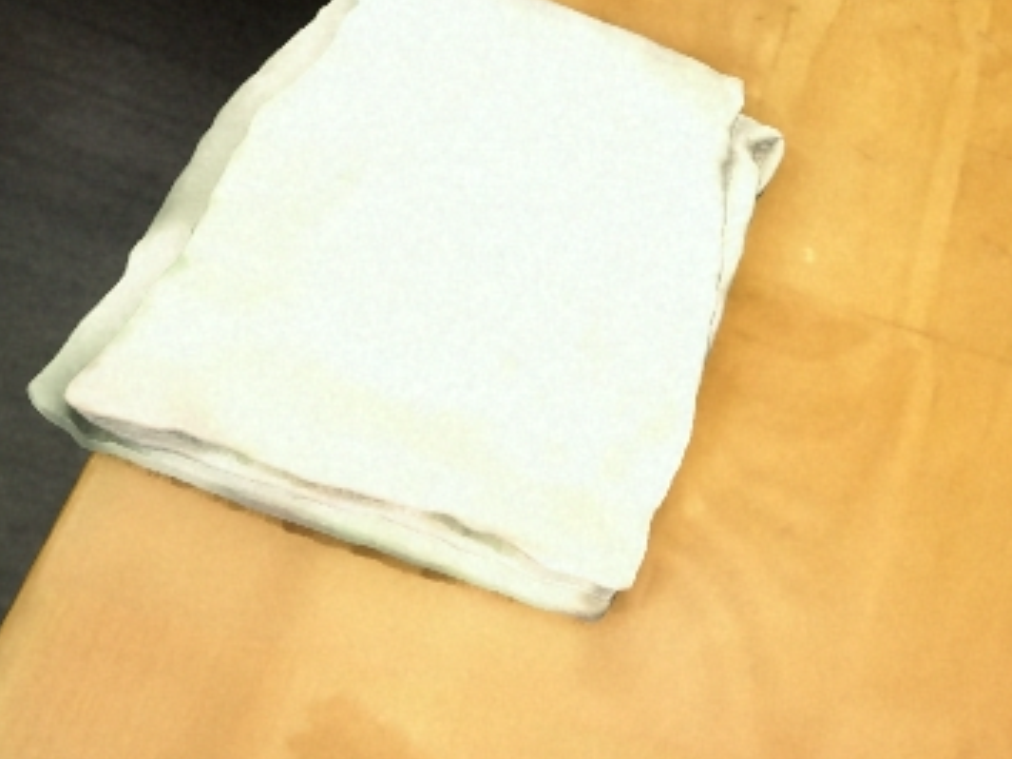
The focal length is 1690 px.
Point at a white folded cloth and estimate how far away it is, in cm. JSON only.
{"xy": [397, 243], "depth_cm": 51.9}
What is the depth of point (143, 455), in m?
0.476
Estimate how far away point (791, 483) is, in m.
0.527
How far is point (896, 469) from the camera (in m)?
0.539
